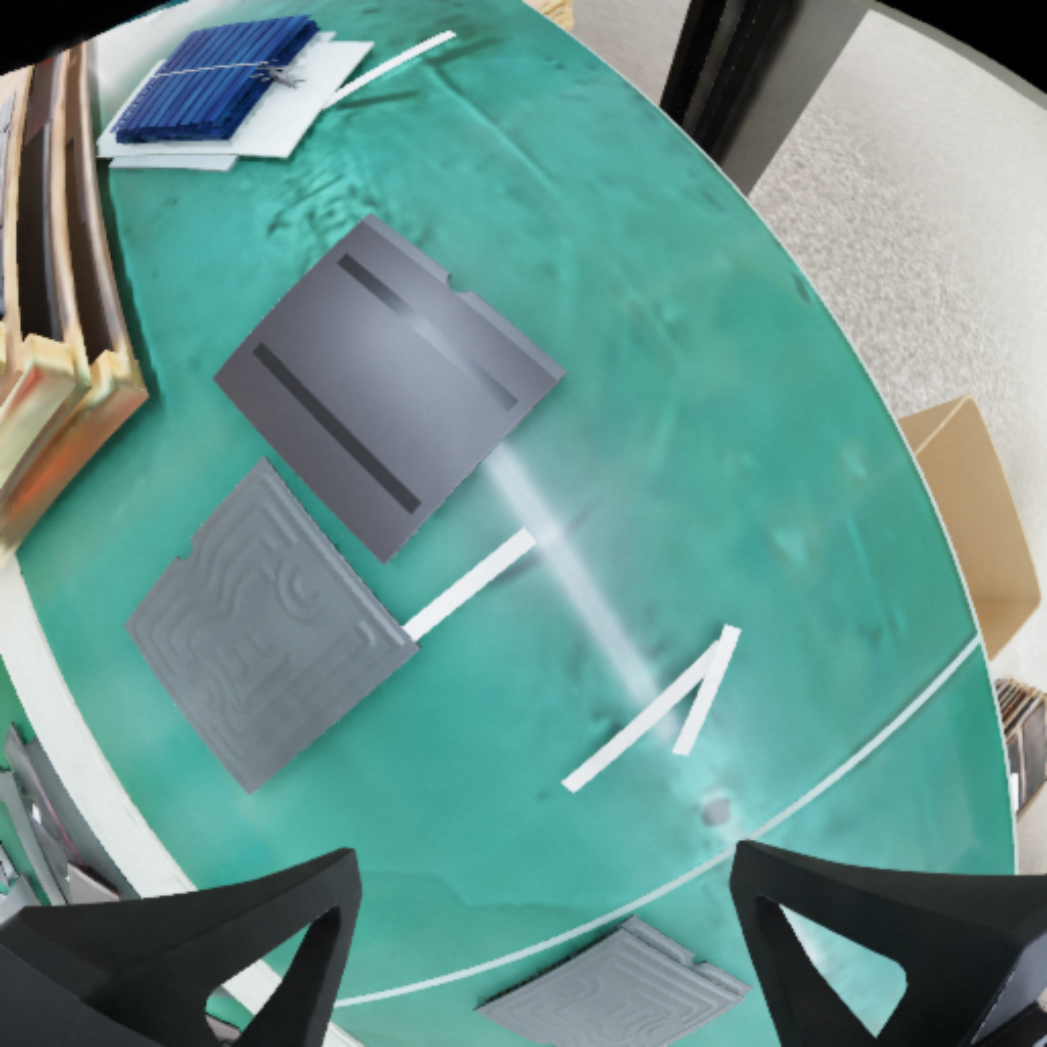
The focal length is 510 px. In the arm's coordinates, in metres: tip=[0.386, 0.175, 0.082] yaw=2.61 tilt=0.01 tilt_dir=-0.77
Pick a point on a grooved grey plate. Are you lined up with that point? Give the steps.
Grooved grey plate: at (657, 1013)
Spot straight below the gripper: (544, 797)
Offset right in the image ≈ 0.044 m
Offset up in the image ≈ -0.106 m
Image right, in the arm's axes = (cos(yaw), sin(yaw)) = (cos(2.61), sin(2.61)) = (-0.862, 0.507)
Image up, in the arm's axes = (-sin(yaw), cos(yaw)) = (-0.507, -0.862)
Move = offset right * image right + offset up * image up = 0.044 * (-0.862, 0.507) + (-0.106) * (-0.507, -0.862) = (0.016, 0.114) m
New position = tip + move = (0.386, 0.175) + (0.016, 0.114) = (0.402, 0.289) m
Distance to move = sqrt(0.016^2 + 0.114^2) = 0.115 m
Lined up (within 0.02 m)? 0.115 >= 0.02, so no
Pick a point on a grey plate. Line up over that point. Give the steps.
Grey plate: at (352, 385)
Spot straight below the gripper: (544, 797)
Offset right in the image ≈ -0.052 m
Offset up in the image ≈ 0.116 m
Image right, in the arm's axes = (cos(yaw), sin(yaw)) = (cos(2.61), sin(2.61)) = (-0.862, 0.507)
Image up, in the arm's axes = (-sin(yaw), cos(yaw)) = (-0.507, -0.862)
Move = offset right * image right + offset up * image up = -0.052 * (-0.862, 0.507) + 0.116 * (-0.507, -0.862) = (-0.014, -0.126) m
New position = tip + move = (0.386, 0.175) + (-0.014, -0.126) = (0.372, 0.049) m
Distance to move = sqrt((-0.014)^2 + (-0.126)^2) = 0.127 m
Lined up before moving (within 0.02 m)? 0.127 >= 0.02, so no
